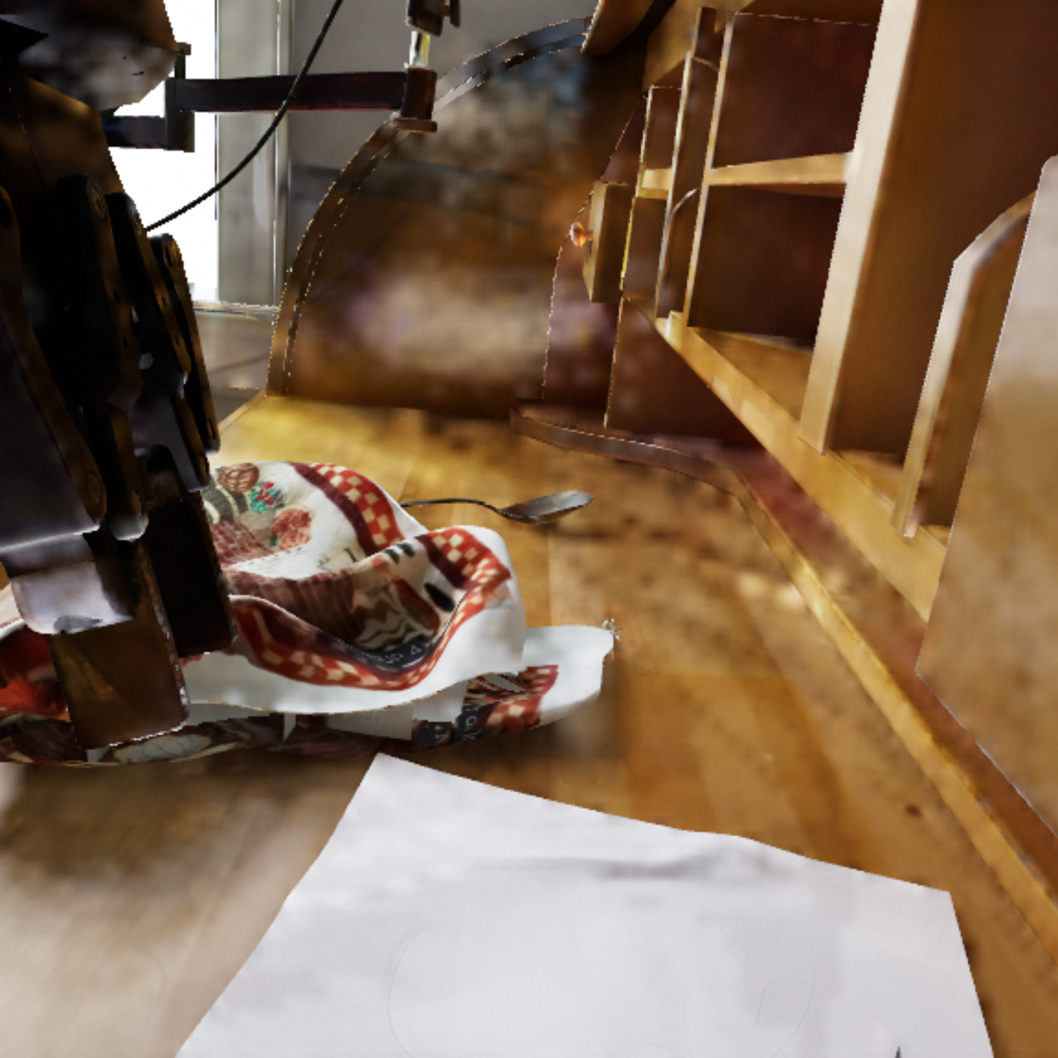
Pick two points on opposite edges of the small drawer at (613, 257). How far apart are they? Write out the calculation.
Physical span ≈ 8.0 cm
Edge pixels: (608, 302), (623, 183)
Apparent span = √((623 − 608)² + (302 − 183)²) = 120 px
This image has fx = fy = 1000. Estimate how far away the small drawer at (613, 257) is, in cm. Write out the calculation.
Depth = focal length × physical span ÷ apparent span = 1000 × 8.0 ÷ 120 = 66.7 cm
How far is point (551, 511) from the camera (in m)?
0.73
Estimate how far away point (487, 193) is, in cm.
98.2
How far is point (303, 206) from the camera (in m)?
1.09
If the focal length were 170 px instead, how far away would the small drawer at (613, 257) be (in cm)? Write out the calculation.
Depth = focal length × physical span ÷ apparent span = 170 × 8.0 ÷ 120 = 11.3 cm
